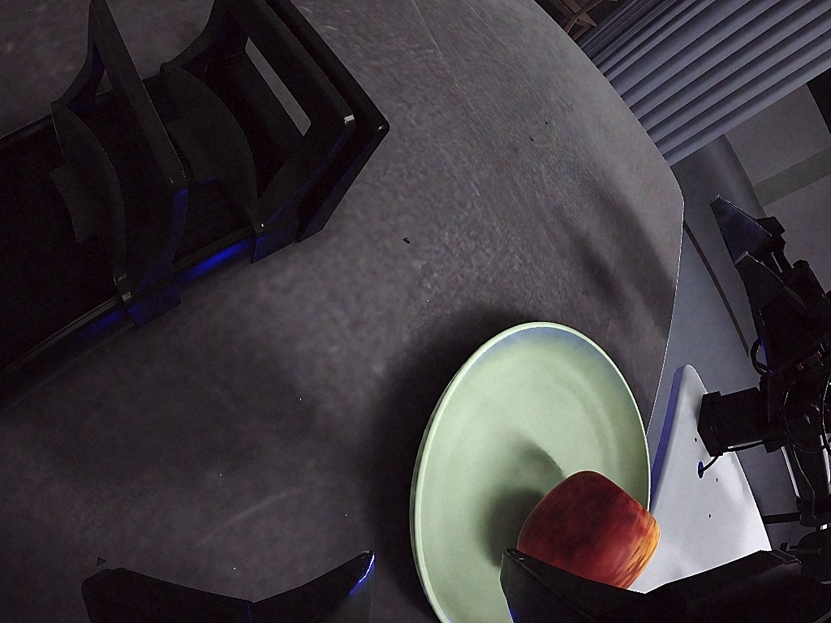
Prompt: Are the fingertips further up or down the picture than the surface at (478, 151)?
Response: down

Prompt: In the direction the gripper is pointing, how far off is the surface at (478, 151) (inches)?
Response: around 5.9 inches

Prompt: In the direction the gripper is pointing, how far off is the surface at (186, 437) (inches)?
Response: around 1.0 inches

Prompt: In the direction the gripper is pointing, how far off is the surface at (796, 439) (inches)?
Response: around 6.9 inches

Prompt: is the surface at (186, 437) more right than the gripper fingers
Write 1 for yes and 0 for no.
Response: 0

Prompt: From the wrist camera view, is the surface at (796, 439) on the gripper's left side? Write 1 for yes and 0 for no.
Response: 0

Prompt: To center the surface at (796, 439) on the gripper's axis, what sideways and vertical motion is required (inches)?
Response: right by 15.5 inches; down by 1.4 inches

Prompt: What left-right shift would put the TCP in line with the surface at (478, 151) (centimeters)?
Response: right by 4.0 centimeters

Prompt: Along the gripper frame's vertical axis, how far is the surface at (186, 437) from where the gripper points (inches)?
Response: up by 1.3 inches

